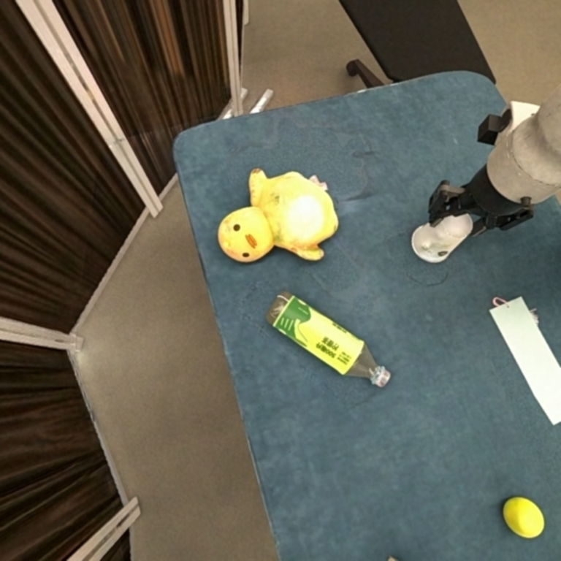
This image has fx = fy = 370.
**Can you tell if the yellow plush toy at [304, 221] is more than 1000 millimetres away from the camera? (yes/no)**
no

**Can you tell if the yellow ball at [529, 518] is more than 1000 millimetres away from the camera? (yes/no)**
no

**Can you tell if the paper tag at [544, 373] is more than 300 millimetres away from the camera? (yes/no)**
yes

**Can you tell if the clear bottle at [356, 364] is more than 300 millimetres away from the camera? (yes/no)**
yes

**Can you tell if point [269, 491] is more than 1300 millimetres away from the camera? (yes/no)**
no

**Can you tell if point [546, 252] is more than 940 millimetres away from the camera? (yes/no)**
no

